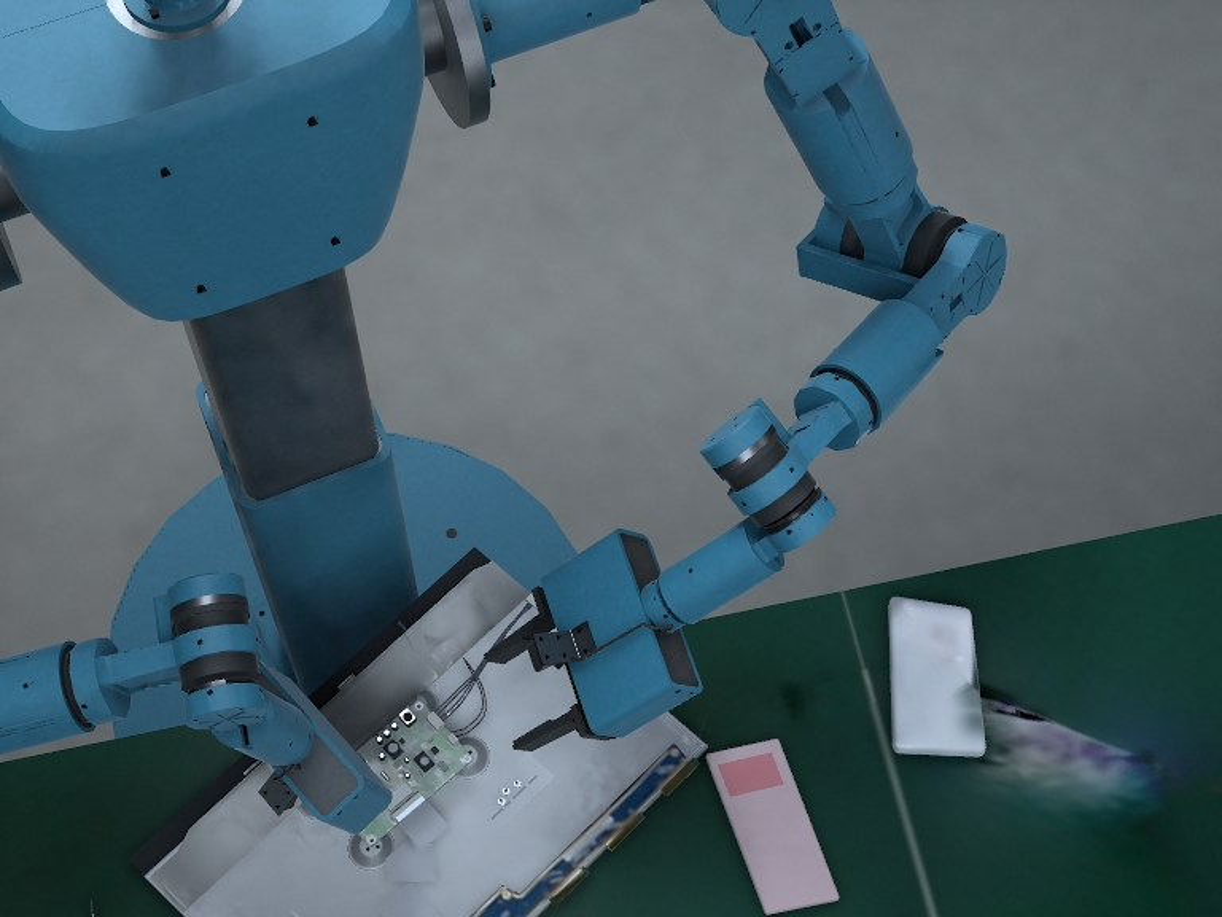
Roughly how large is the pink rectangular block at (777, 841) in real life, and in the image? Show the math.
Actual size ≈ 14.9 cm
Edge pixels: (741, 746), (802, 907)
Apparent size = √((802 − 741)² + (907 − 746)²) = 172 px
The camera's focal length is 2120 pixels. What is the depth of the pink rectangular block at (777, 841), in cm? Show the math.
Distance = focal length × actual size / apparent size = 2120 × 14.9 / 172 = 183.7 cm
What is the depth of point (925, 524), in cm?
277.8
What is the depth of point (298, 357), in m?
1.678
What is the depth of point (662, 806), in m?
1.835
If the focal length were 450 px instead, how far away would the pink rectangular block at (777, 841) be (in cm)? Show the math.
Distance = focal length × actual size / apparent size = 450 × 14.9 / 172 = 39.0 cm
